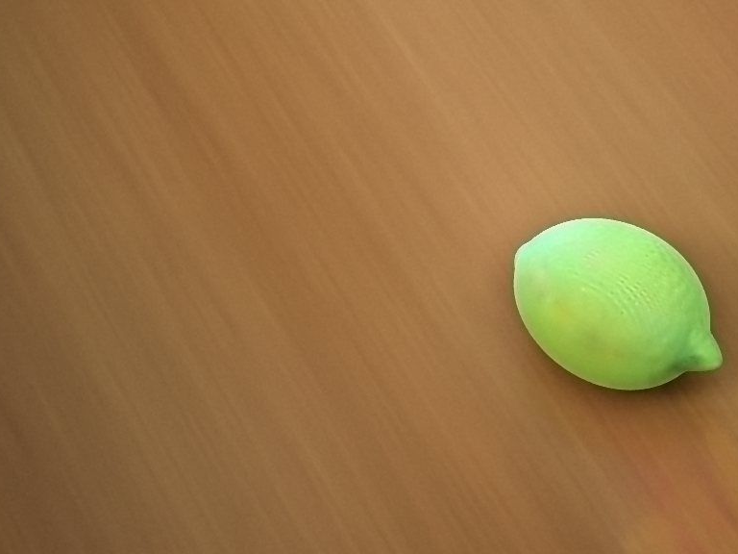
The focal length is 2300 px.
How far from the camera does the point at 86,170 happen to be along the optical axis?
73.4 cm

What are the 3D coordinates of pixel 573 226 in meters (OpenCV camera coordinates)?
(0.058, -0.014, 0.656)

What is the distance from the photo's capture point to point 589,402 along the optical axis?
67.2cm

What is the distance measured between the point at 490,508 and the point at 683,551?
0.056m

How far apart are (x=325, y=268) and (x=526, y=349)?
0.225 feet

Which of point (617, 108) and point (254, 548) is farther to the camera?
point (617, 108)

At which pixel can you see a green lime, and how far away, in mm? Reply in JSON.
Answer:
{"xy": [633, 300], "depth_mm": 637}

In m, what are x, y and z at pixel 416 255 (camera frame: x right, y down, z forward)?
(0.015, -0.007, 0.704)

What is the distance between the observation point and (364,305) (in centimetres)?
69.8

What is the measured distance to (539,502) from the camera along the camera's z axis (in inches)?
25.92

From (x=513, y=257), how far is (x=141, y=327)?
0.116 meters

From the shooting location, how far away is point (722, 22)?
0.734 m

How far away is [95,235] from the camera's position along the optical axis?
0.721 metres

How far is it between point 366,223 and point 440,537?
4.27 inches

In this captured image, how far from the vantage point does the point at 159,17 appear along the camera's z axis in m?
0.762

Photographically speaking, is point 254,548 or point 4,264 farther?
point 4,264

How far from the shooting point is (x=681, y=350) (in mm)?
643
